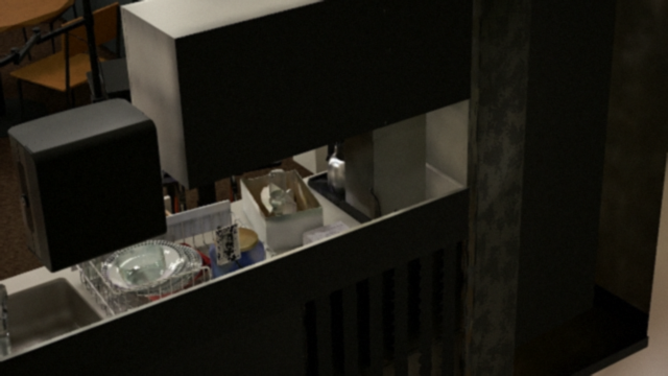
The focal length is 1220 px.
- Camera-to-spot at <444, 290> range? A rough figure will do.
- 421 centimeters
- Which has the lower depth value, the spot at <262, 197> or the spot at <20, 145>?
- the spot at <20, 145>
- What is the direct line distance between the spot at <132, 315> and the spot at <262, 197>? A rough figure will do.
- 80 centimeters
